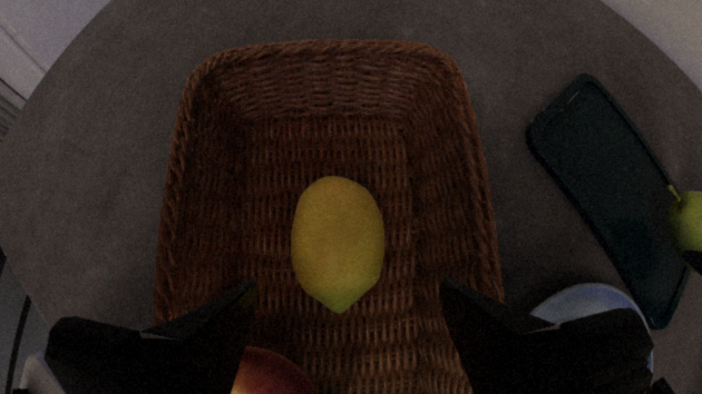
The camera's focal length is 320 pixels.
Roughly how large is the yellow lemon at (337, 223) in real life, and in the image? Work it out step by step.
Real size ≈ 7.5 cm
Edge pixels: (337, 176), (337, 312)
Apparent size = 312 − 176 = 136 px
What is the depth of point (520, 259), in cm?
22.2
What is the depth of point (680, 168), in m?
0.252
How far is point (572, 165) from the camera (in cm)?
24.1
